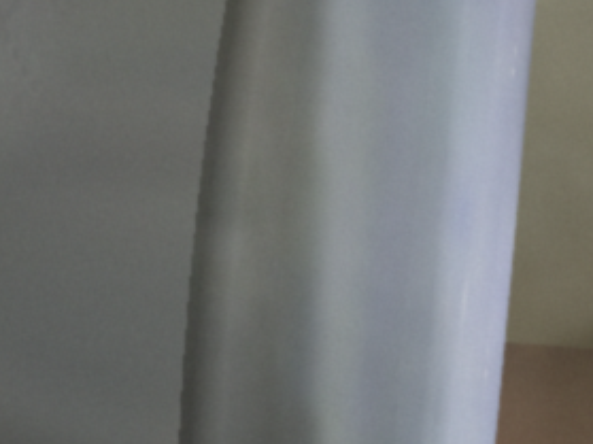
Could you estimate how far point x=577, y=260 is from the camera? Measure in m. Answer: Around 0.671m.
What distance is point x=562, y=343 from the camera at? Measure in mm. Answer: Point x=562, y=343 sits about 736mm away.
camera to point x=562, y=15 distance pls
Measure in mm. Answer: The depth is 541mm.
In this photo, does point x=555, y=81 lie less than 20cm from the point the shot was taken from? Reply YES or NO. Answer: NO
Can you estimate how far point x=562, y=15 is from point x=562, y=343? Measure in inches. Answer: It's about 11.3in.
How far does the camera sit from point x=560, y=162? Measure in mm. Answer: Around 614mm.
